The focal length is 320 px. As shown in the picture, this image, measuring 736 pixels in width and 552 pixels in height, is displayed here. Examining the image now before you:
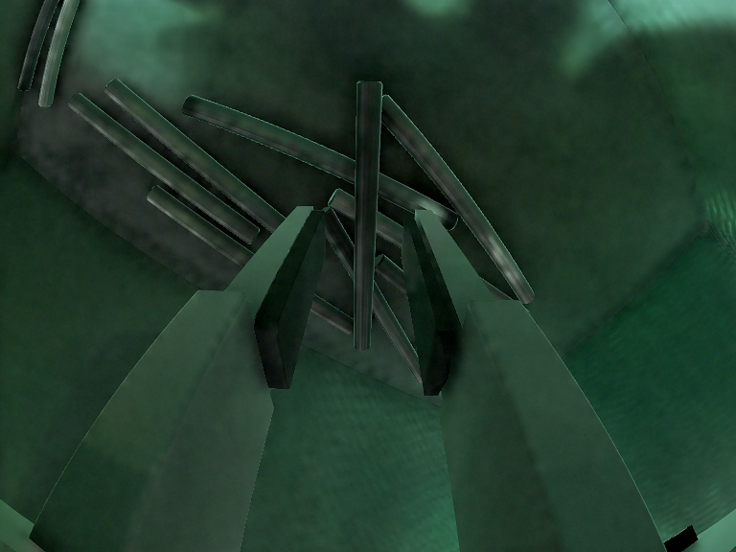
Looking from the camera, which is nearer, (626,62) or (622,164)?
(626,62)

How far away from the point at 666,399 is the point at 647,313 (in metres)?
0.042

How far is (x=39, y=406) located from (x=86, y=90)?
0.102 metres

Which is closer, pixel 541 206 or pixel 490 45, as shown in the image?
pixel 490 45

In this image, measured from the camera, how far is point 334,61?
2.84 inches

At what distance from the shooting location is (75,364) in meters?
0.063

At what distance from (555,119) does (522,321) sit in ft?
0.269

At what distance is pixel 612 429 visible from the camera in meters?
0.099

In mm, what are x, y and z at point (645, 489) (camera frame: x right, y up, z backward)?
(109, -84, -72)

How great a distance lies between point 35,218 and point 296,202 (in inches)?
4.17

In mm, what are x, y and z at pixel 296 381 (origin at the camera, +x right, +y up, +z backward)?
(-27, -40, -116)

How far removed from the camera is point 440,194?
94 mm

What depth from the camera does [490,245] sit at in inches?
3.80

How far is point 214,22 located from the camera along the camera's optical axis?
0.063m

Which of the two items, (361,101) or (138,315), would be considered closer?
(361,101)

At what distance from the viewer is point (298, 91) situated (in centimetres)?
7.6

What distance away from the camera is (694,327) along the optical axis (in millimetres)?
86
